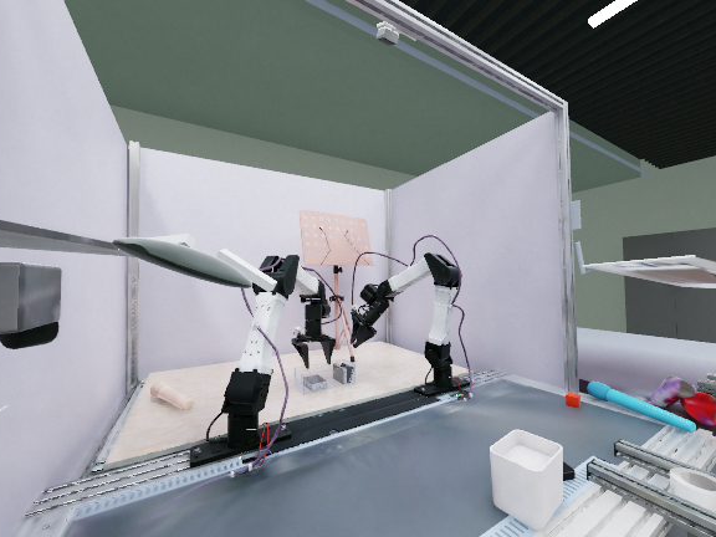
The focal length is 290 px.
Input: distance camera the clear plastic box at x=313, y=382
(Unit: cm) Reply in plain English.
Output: Approximately 97.4 centimeters.
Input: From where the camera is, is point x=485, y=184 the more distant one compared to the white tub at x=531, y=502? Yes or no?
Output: yes
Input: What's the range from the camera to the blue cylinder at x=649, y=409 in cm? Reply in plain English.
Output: Its depth is about 68.2 centimeters.
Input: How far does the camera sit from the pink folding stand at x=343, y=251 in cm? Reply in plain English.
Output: Estimated at 146.7 centimeters.
